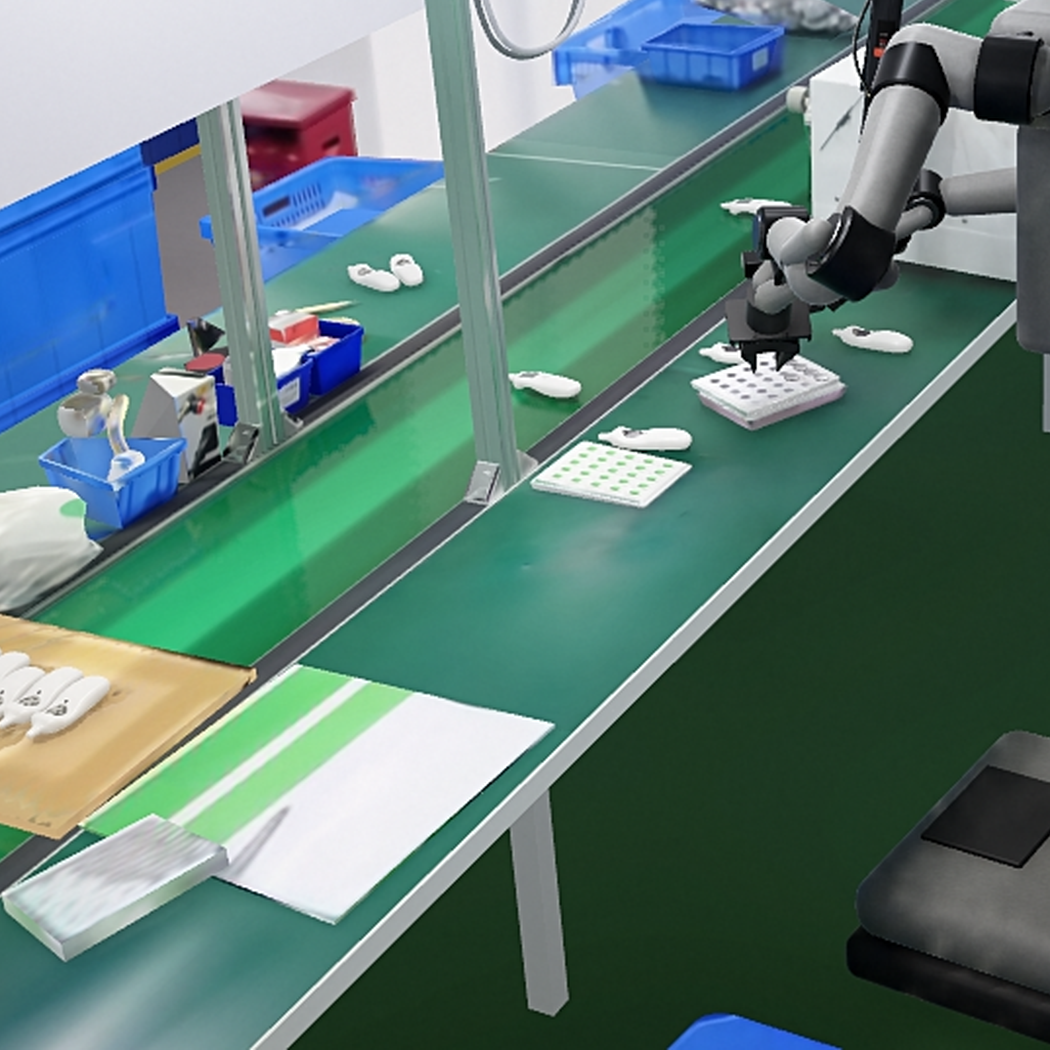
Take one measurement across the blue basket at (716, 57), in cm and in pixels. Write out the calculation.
Actual span ≈ 23.1 cm
Edge pixels: (647, 55), (772, 60)
Span in the image = √((772 − 647)² + (60 − 55)²) = 125 px
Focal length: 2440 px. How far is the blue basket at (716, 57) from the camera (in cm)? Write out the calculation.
Distance from the camera = focal length × actual span ÷ span in the image = 2440 × 23.1 ÷ 125 = 450.9 cm
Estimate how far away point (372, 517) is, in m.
2.952
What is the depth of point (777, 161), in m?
4.061
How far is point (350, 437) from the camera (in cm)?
316.9
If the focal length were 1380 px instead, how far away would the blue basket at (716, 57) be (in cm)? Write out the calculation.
Distance from the camera = focal length × actual span ÷ span in the image = 1380 × 23.1 ÷ 125 = 255.0 cm
